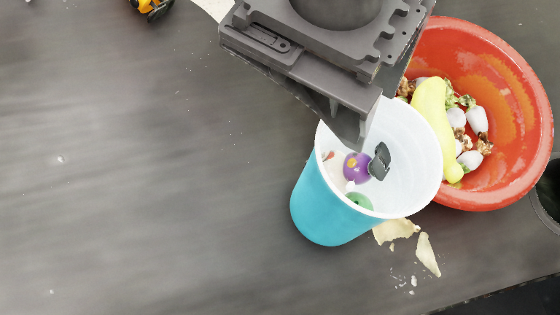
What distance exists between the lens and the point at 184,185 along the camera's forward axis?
2.204ft

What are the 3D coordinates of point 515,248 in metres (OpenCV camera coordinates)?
(0.202, 0.078, 0.735)

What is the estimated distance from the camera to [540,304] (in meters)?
1.590

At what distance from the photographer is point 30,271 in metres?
0.612

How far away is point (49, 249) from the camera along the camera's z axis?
622 mm

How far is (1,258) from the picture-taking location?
610 millimetres

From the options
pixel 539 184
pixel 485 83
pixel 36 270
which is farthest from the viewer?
pixel 539 184

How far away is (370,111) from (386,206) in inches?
7.30

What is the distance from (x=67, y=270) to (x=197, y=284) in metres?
0.096

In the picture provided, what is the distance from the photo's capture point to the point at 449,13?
820 mm

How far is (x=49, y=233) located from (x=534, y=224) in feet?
1.354

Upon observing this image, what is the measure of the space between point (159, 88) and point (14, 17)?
129 millimetres

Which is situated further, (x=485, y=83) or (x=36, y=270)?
(x=485, y=83)

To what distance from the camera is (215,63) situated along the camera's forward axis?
72.4cm

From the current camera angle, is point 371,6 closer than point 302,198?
Yes

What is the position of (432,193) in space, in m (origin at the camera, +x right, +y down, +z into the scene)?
(0.106, 0.025, 0.594)

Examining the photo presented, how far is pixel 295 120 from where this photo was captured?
72.4 cm

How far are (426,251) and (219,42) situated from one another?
0.297 metres

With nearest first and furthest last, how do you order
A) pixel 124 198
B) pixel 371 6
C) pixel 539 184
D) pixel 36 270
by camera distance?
pixel 371 6
pixel 36 270
pixel 124 198
pixel 539 184

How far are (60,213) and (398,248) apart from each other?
0.890 ft

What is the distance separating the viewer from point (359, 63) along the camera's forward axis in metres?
0.476

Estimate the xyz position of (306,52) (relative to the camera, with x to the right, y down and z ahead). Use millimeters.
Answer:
(16, -61, 501)

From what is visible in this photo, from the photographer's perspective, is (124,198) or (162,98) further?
(162,98)
